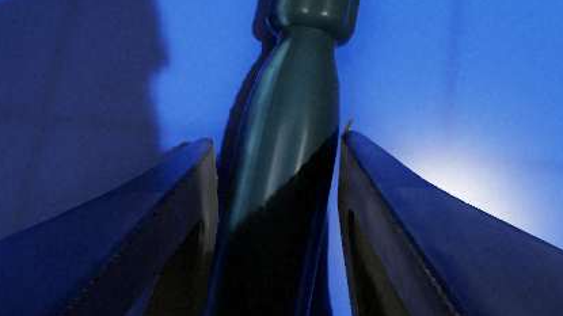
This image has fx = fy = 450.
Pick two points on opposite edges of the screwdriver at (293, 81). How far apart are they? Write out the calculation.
True size ~ 1.9 cm
Edge pixels: (257, 75), (340, 89)
Apparent size = sqrt((340 - 257)**2 + (89 - 75)**2) = 84 px
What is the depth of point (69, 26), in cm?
12.0
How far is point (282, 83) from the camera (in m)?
0.097
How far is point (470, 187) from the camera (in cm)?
11.7
